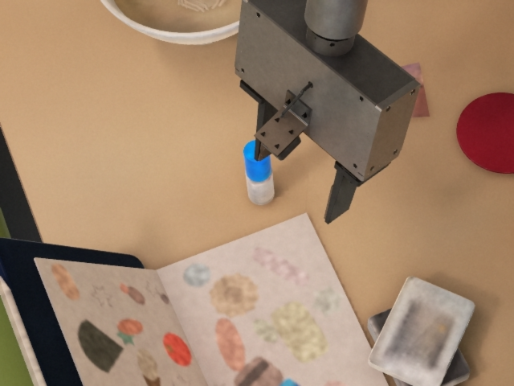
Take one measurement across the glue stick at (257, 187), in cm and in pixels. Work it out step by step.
True size: about 2.5 cm
Opposite edges: (247, 188), (273, 186)
Apparent size = sqrt((273 - 247)^2 + (188 - 186)^2) = 26 px
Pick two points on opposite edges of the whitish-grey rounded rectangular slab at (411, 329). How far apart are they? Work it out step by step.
True size: about 6.6 cm
Opposite edges: (387, 318), (456, 349)
Apparent size = sqrt((456 - 387)^2 + (349 - 318)^2) = 76 px
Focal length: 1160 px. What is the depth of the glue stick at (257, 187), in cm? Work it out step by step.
Distance = focal length * true size / apparent size = 1160 * 2.5 / 26 = 111.5 cm
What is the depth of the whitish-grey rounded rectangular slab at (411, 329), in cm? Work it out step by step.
Distance = focal length * true size / apparent size = 1160 * 6.6 / 76 = 100.7 cm
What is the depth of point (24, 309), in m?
0.932
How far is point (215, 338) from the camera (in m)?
1.054
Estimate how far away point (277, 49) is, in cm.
89.1
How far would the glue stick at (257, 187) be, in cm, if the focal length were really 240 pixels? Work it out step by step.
Distance = focal length * true size / apparent size = 240 * 2.5 / 26 = 23.1 cm
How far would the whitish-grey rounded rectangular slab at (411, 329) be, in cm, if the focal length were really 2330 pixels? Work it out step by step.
Distance = focal length * true size / apparent size = 2330 * 6.6 / 76 = 202.3 cm
